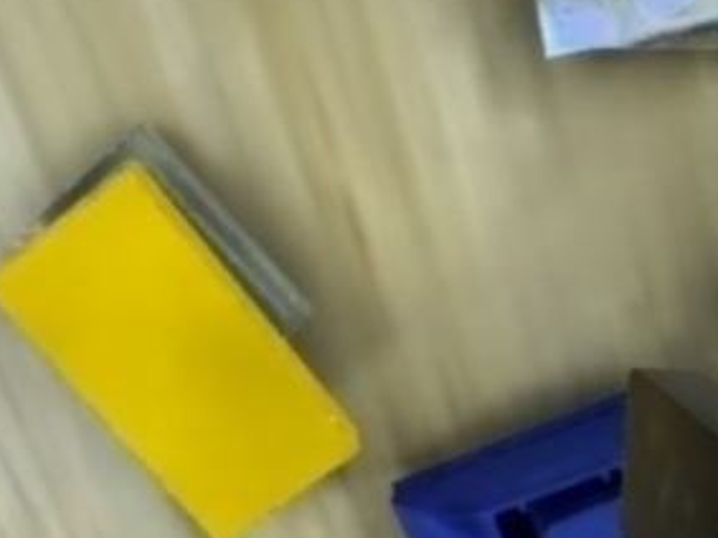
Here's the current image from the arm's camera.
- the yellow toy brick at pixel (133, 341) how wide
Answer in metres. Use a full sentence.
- The yellow toy brick at pixel (133, 341) is roughly 0.033 meters across.
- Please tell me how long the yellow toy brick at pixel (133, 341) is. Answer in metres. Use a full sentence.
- From one end to the other, the yellow toy brick at pixel (133, 341) is roughly 0.063 meters.
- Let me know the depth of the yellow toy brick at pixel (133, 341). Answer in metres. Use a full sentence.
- The camera sees the yellow toy brick at pixel (133, 341) at a depth of 0.173 meters.
